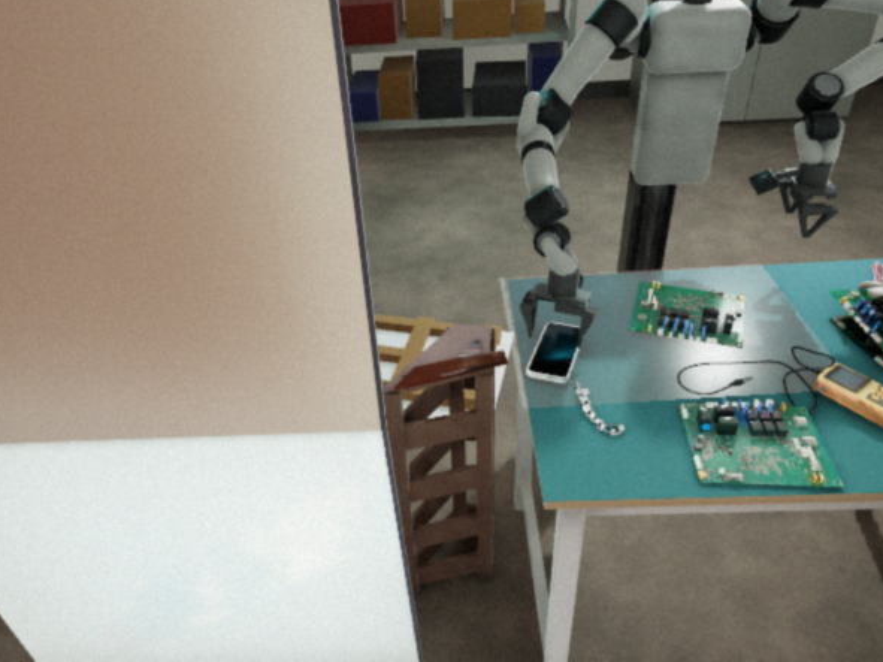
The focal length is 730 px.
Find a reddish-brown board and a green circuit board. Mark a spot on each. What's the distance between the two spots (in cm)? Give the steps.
Reddish-brown board: at (440, 371), depth: about 140.8 cm
Green circuit board: at (658, 307), depth: about 147.9 cm
Difference across the image: about 46.6 cm
Depth difference = 147.9 - 140.8 = 7.1 cm
Distance = sqrt(difference across the image^2 + depth difference^2) = sqrt(46.6^2 + 7.1^2) = 47.1 cm
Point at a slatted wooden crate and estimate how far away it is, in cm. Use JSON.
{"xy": [434, 493], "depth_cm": 162.8}
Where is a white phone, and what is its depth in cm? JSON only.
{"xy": [544, 359], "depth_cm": 137.0}
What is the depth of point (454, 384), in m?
1.632
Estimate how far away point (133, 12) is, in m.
0.777
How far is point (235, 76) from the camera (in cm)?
81.4
